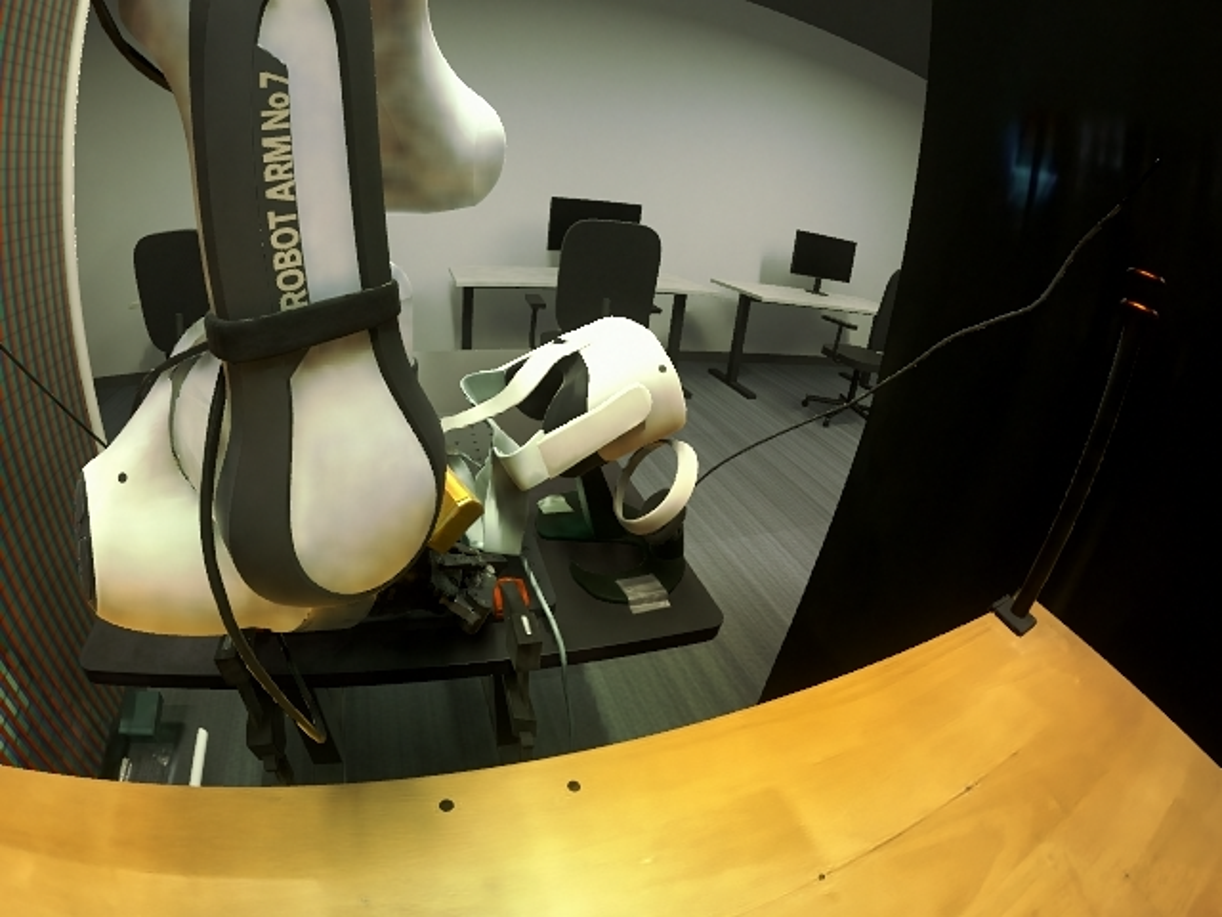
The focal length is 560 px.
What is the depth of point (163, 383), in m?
0.202
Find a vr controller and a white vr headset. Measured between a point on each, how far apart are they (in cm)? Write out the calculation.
Vr controller: at (661, 514), depth ≈ 46.3 cm
White vr headset: at (594, 373), depth ≈ 44.2 cm
Difference across the image ≈ 12.7 cm
Depth difference = 46.3 - 44.2 = 2.1 cm
Distance = √(difference across the image² + depth difference²) = √(12.7² + 2.1²) = 12.9 cm
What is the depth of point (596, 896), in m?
0.242
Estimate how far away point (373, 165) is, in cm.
15.0
